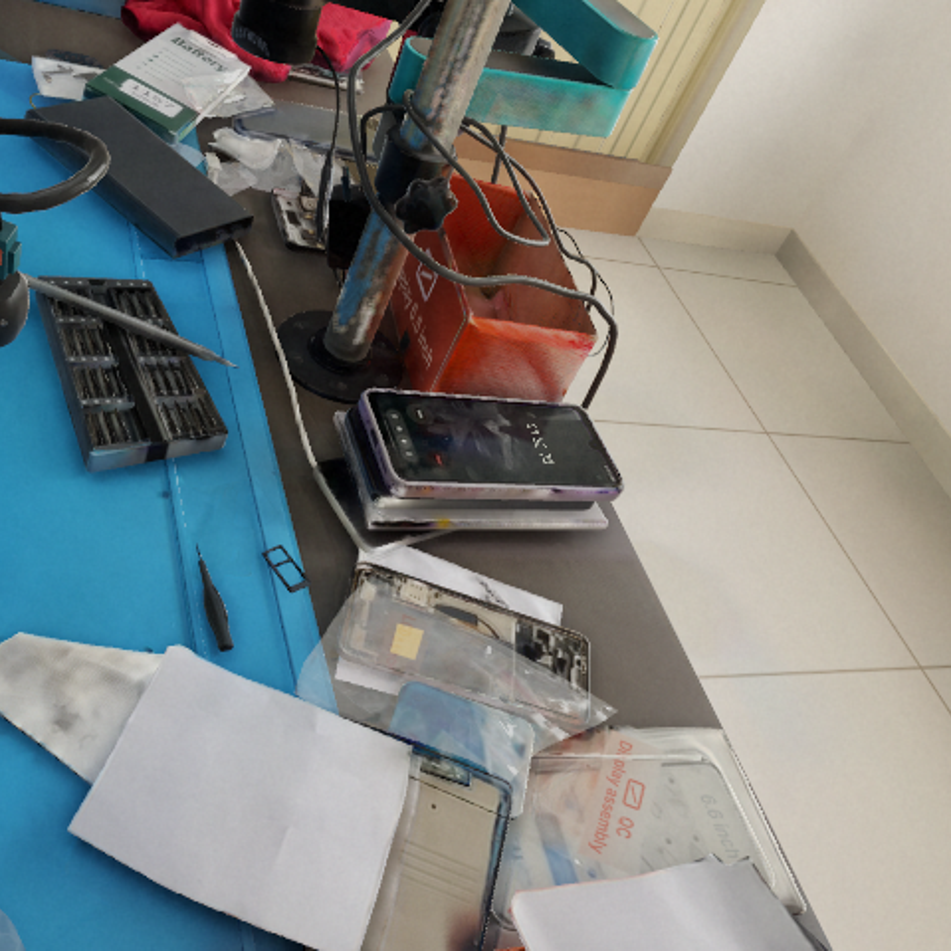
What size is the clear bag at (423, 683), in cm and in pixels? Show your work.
Actual size ~ 12.8 cm
Edge pixels: (325, 632), (545, 746)
Size in pixels = sqrt((545 - 325)**2 + (746 - 632)**2) = 248 px
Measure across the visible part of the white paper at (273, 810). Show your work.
Actual size ~ 13.2 cm
Edge pixels: (116, 742), (386, 859)
Size in pixels = sqrt((386 - 116)**2 + (859 - 742)**2) = 294 px
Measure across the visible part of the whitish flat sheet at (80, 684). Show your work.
Actual size ~ 6.9 cm
Edge pixels: (16, 634), (127, 720)
Size in pixels = sqrt((127 - 16)**2 + (720 - 634)**2) = 140 px
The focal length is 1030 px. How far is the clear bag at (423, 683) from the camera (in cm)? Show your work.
Depth = focal length * actual size / size in pixels = 1030 * 12.8 / 248 = 53.2 cm
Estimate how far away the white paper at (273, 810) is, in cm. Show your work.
Depth = focal length * actual size / size in pixels = 1030 * 13.2 / 294 = 46.2 cm
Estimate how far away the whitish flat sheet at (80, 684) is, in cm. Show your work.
Depth = focal length * actual size / size in pixels = 1030 * 6.9 / 140 = 50.8 cm
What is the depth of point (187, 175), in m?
0.786
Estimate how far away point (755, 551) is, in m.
2.002
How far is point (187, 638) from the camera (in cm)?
52.4
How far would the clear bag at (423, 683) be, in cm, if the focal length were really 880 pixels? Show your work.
Depth = focal length * actual size / size in pixels = 880 * 12.8 / 248 = 45.4 cm
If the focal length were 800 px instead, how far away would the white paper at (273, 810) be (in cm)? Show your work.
Depth = focal length * actual size / size in pixels = 800 * 13.2 / 294 = 35.9 cm
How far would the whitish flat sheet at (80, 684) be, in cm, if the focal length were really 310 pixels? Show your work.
Depth = focal length * actual size / size in pixels = 310 * 6.9 / 140 = 15.3 cm
